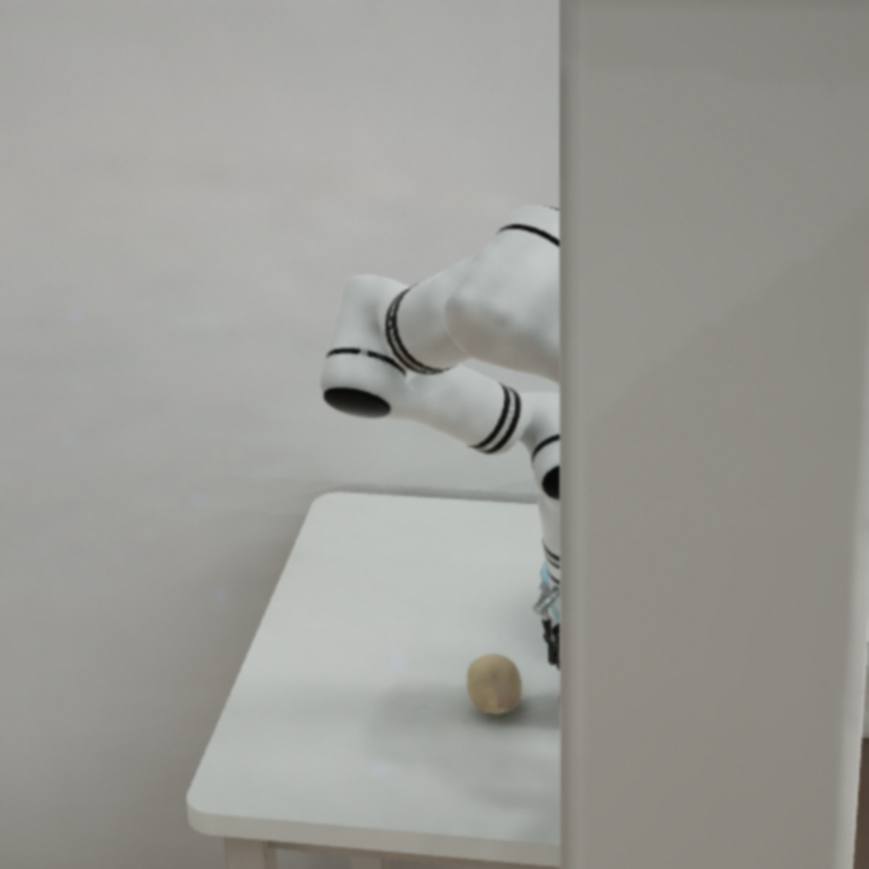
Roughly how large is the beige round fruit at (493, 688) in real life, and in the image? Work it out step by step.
True span ≈ 5.6 cm
Endpoints: (493, 654), (493, 712)
Span in the image = 712 − 654 = 58 px
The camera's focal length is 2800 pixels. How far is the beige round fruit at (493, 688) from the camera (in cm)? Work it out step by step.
Distance from the camera = focal length × true span ÷ span in the image = 2800 × 5.6 ÷ 58 = 270.3 cm
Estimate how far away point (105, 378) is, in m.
3.03
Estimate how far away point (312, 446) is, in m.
3.02
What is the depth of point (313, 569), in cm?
290.5
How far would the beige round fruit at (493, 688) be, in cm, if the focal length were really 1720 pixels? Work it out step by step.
Distance from the camera = focal length × true span ÷ span in the image = 1720 × 5.6 ÷ 58 = 166.1 cm
